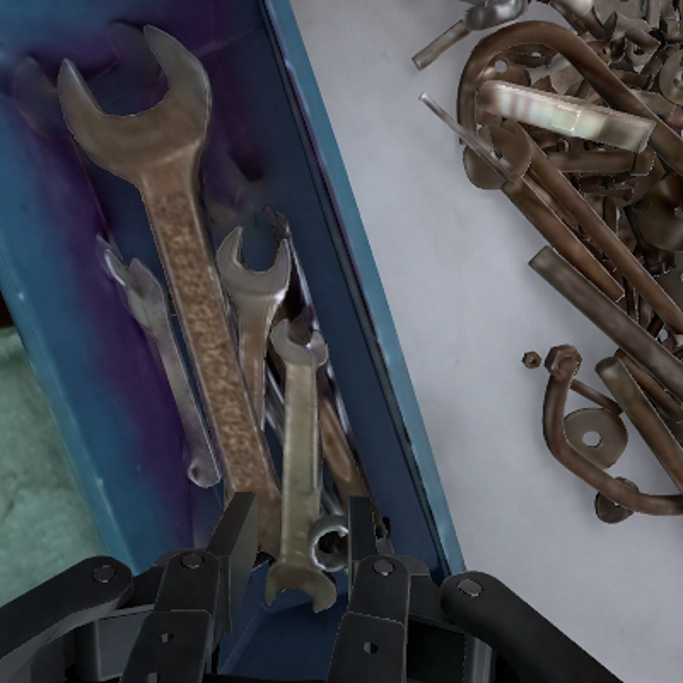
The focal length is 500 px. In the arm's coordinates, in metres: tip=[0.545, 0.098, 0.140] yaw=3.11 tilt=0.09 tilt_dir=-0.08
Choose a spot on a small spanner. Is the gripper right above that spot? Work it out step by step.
Small spanner: pixel (296, 354)
Spot straight below the gripper: (325, 459)
Gap right in the image ≈ -0.011 m
Gap up in the image ≈ 0.047 m
Image right, in the arm's axes = (cos(yaw), sin(yaw)) = (cos(3.11), sin(3.11)) = (-1.000, 0.032)
Image up, in the arm's axes = (-sin(yaw), cos(yaw)) = (-0.032, -1.000)
Move = gap right * image right + gap up * image up = -0.011 * (-1.000, 0.032) + 0.047 * (-0.032, -1.000) = (0.009, -0.047) m
New position = tip + move = (0.545, 0.098) + (0.009, -0.047) = (0.554, 0.051) m
Length of the move = sqrt(0.009^2 + (-0.047)^2) = 0.048 m
Lined up (within 0.02 m)? 0.048 >= 0.02, so no
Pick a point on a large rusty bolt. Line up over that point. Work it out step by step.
Large rusty bolt: pixel (642, 417)
Spot straight below the gripper: (325, 459)
Gap right in the image ≈ 0.122 m
Gap up in the image ≈ 0.027 m
Image right, in the arm's axes = (cos(yaw), sin(yaw)) = (cos(3.11), sin(3.11)) = (-1.000, 0.032)
Image up, in the arm's axes = (-sin(yaw), cos(yaw)) = (-0.032, -1.000)
Move = gap right * image right + gap up * image up = 0.122 * (-1.000, 0.032) + 0.027 * (-0.032, -1.000) = (-0.123, -0.023) m
New position = tip + move = (0.545, 0.098) + (-0.123, -0.023) = (0.422, 0.075) m
Length of the move = sqrt((-0.123)^2 + (-0.023)^2) = 0.125 m
Lined up before the move (within 0.02 m)? 0.125 >= 0.02, so no
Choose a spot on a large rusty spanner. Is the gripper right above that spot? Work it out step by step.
Large rusty spanner: pixel (183, 134)
Spot straight below the gripper: (325, 459)
Gap right in the image ≈ -0.055 m
Gap up in the image ≈ 0.129 m
Image right, in the arm's axes = (cos(yaw), sin(yaw)) = (cos(3.11), sin(3.11)) = (-1.000, 0.032)
Image up, in the arm's axes = (-sin(yaw), cos(yaw)) = (-0.032, -1.000)
Move = gap right * image right + gap up * image up = -0.055 * (-1.000, 0.032) + 0.129 * (-0.032, -1.000) = (0.051, -0.131) m
New position = tip + move = (0.545, 0.098) + (0.051, -0.131) = (0.596, -0.033) m
Length of the move = sqrt(0.051^2 + (-0.131)^2) = 0.141 m
Lined up (within 0.02 m)? 0.141 >= 0.02, so no
